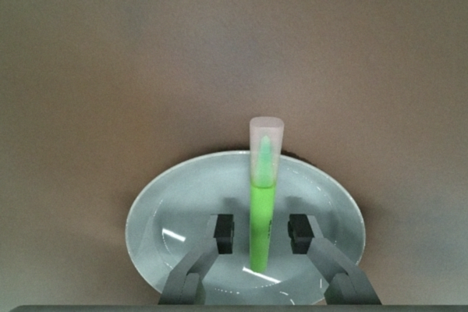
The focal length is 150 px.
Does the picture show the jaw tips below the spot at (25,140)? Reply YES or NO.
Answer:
YES.
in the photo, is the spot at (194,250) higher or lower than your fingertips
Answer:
In the photo, the spot at (194,250) appears lower than the fingertips.
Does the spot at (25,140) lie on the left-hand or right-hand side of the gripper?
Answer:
Left.
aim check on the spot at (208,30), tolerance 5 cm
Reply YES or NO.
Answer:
NO.
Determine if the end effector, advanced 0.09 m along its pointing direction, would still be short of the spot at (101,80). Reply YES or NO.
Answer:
NO.
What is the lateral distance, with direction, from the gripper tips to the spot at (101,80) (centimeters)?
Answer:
Close to 9.9 cm to the left.
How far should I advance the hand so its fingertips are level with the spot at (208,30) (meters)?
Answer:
0.042 m more.
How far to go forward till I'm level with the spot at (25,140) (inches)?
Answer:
1.3 in in the pointing direction.
